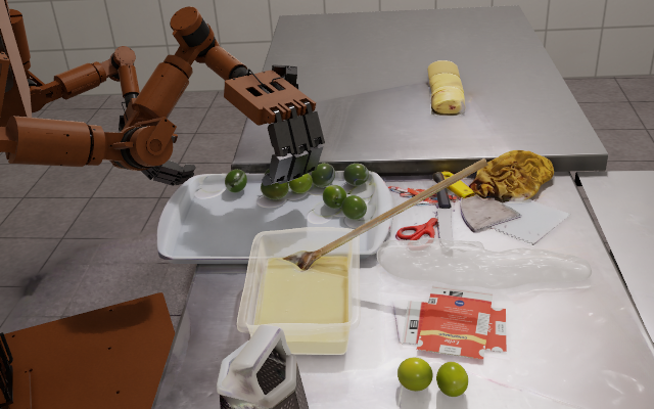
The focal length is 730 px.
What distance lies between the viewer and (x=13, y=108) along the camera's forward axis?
145.7 cm

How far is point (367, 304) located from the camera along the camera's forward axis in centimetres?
124.7

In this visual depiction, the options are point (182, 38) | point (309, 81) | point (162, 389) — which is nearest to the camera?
point (162, 389)

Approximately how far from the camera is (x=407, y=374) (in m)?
1.049

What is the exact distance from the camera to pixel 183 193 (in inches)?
60.98

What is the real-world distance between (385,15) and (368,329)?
1511 millimetres

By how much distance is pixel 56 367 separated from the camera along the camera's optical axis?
205.7cm

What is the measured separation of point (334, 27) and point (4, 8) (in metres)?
1.083

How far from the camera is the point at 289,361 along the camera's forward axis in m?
0.928

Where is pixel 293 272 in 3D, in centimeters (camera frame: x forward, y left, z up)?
(127.7, 5.8, -11.9)

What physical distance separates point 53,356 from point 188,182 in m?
0.849

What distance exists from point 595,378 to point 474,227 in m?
0.415

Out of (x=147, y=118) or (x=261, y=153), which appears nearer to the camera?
(x=147, y=118)

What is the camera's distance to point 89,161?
1.321 meters

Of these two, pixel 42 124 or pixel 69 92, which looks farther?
pixel 69 92

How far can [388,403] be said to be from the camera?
1.056 meters

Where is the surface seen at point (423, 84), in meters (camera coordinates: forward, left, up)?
(1.935, -0.256, 0.318)
